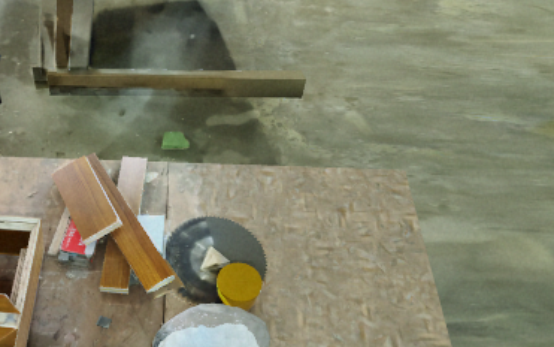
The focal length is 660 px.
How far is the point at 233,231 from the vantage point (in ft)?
4.887

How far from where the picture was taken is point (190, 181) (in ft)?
5.160

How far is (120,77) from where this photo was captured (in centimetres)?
279.5

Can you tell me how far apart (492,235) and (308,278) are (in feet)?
4.698

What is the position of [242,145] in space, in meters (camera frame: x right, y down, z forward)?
(-0.149, -0.115, 2.790)

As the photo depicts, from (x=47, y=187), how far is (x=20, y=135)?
1280 millimetres

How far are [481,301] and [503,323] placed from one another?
0.102m

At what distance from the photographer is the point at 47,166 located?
1.534 m

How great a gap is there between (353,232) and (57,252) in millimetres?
666

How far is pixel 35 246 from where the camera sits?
4.085 ft

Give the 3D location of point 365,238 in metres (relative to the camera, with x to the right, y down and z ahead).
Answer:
(0.194, 0.148, 1.540)

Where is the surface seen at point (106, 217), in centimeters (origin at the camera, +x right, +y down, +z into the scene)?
(-36.9, 9.5, 139.5)

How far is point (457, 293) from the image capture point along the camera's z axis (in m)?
2.458

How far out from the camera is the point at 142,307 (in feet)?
4.350

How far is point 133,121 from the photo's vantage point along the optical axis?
2.790 metres

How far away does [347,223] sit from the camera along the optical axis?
5.123 ft
